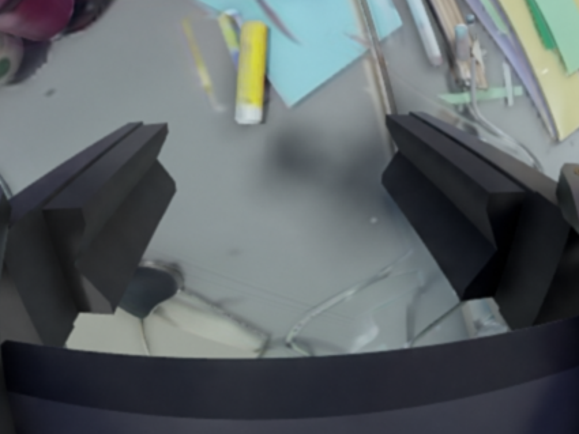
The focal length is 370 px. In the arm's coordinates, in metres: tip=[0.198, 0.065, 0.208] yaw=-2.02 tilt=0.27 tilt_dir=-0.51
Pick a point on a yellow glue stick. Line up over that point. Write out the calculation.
Yellow glue stick: pixel (245, 76)
Where the gripper would land: (268, 142)
Offset right in the image ≈ -0.014 m
Offset up in the image ≈ 0.047 m
Image right, in the arm's axes = (cos(yaw), sin(yaw)) = (cos(-2.02), sin(-2.02)) = (-0.434, -0.901)
Image up, in the arm's axes = (-sin(yaw), cos(yaw)) = (0.901, -0.434)
Move = offset right × image right + offset up × image up = -0.014 × (-0.434, -0.901) + 0.047 × (0.901, -0.434) = (0.048, -0.008) m
Goal = tip + move = (0.198, 0.065) + (0.048, -0.008) = (0.246, 0.057) m
Length of the move = √(0.048² + (-0.008)²) = 0.049 m
Already lined up (within 0.02 m)? 0.049 ≥ 0.02, so no
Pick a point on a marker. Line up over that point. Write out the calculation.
Marker: pixel (412, 0)
Where the gripper would land: (268, 142)
Offset right in the image ≈ 0.115 m
Offset up in the image ≈ 0.110 m
Image right, in the arm's axes = (cos(yaw), sin(yaw)) = (cos(-2.02), sin(-2.02)) = (-0.434, -0.901)
Image up, in the arm's axes = (-sin(yaw), cos(yaw)) = (0.901, -0.434)
Move = offset right × image right + offset up × image up = 0.115 × (-0.434, -0.901) + 0.110 × (0.901, -0.434) = (0.049, -0.151) m
Goal = tip + move = (0.198, 0.065) + (0.049, -0.151) = (0.247, -0.086) m
Length of the move = √(0.049² + (-0.151)²) = 0.159 m
Already lined up (within 0.02 m)? 0.159 ≥ 0.02, so no
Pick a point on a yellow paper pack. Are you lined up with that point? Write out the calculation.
Yellow paper pack: pixel (560, 87)
Where the gripper would land: (268, 142)
Offset right in the image ≈ 0.263 m
Offset up in the image ≈ 0.053 m
Image right, in the arm's axes = (cos(yaw), sin(yaw)) = (cos(-2.02), sin(-2.02)) = (-0.434, -0.901)
Image up, in the arm's axes = (-sin(yaw), cos(yaw)) = (0.901, -0.434)
Move = offset right × image right + offset up × image up = 0.263 × (-0.434, -0.901) + 0.053 × (0.901, -0.434) = (-0.066, -0.260) m
Goal = tip + move = (0.198, 0.065) + (-0.066, -0.260) = (0.132, -0.195) m
Length of the move = √((-0.066)² + (-0.260)²) = 0.268 m
Lined up (within 0.02 m)? 0.268 ≥ 0.02, so no
